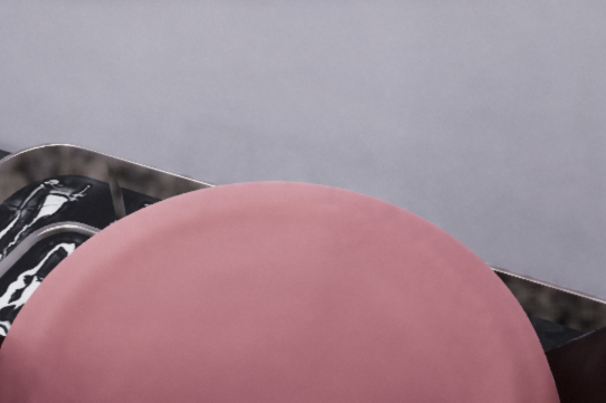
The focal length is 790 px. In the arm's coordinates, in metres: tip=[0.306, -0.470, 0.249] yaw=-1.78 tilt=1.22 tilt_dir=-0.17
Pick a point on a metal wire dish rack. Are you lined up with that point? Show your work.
Metal wire dish rack: at (11, 171)
Going straight down, the gripper lands: below the picture
Error right in the picture: about -0.099 m
Error up in the picture: about 0.139 m
Picture right, in the arm's axes = (cos(yaw), sin(yaw)) = (cos(-1.78), sin(-1.78)) = (-0.208, -0.978)
Picture up, in the arm's axes = (-sin(yaw), cos(yaw)) = (0.978, -0.208)
Move = error right * picture right + error up * picture up = -0.099 * (-0.208, -0.978) + 0.139 * (0.978, -0.208) = (0.157, 0.068) m
New position = tip + move = (0.306, -0.470) + (0.157, 0.068) = (0.463, -0.402) m
Distance to move = sqrt(0.157^2 + 0.068^2) = 0.171 m
Lined up (within 0.02 m)? 0.171 >= 0.02, so no
